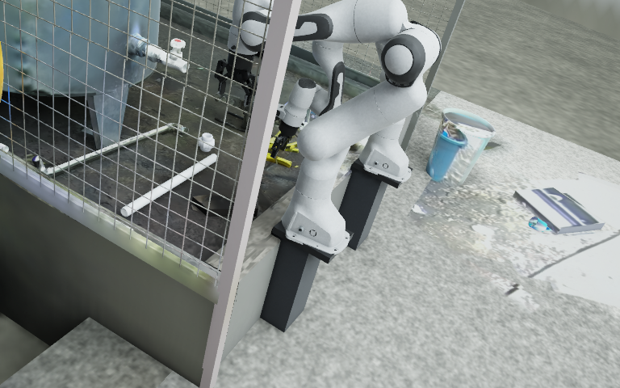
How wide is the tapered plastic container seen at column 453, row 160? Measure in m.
roughly 0.27 meters
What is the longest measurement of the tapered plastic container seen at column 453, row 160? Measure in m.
roughly 0.45 meters
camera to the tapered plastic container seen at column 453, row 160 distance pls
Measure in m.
roughly 2.85 meters
